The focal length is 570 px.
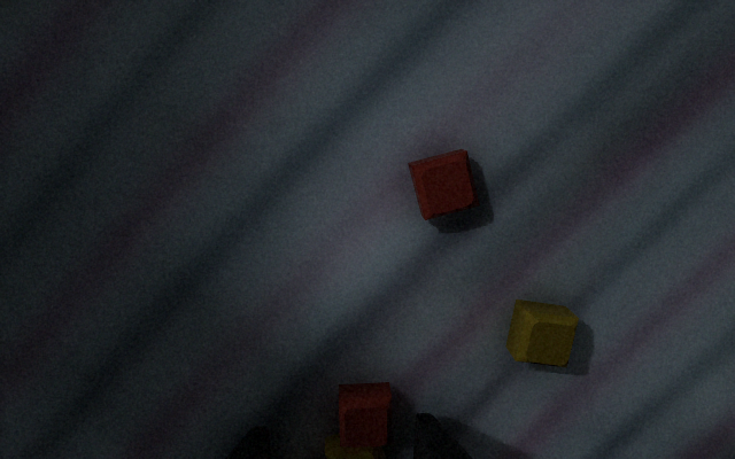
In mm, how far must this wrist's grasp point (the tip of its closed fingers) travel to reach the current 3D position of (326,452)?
5

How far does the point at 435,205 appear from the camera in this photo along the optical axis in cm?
9.7

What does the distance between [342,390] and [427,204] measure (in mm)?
40

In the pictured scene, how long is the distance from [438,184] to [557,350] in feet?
0.124

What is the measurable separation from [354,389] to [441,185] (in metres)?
0.043

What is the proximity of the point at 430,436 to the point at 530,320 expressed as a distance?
2.7 cm

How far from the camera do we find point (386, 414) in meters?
0.104

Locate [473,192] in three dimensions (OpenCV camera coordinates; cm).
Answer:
(1.8, -0.6, 9.7)

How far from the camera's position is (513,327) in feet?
0.355

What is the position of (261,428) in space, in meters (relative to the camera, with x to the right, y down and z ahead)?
(-0.020, 0.037, 0.107)

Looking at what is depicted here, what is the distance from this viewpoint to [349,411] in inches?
4.09

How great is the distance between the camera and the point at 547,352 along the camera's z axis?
4.05 inches

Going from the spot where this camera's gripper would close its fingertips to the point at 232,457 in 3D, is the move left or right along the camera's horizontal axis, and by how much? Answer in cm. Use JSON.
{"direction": "left", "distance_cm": 1.7}

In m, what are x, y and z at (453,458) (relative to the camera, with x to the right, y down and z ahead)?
(0.013, 0.035, 0.088)

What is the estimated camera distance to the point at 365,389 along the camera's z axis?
0.357 feet

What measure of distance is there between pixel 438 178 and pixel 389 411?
0.044m

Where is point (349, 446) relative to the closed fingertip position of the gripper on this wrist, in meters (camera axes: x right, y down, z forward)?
(0.002, -0.002, -0.006)

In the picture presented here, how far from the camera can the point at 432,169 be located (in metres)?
0.095

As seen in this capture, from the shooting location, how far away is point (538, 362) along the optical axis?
0.338 ft

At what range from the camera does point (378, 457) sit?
4.24 inches
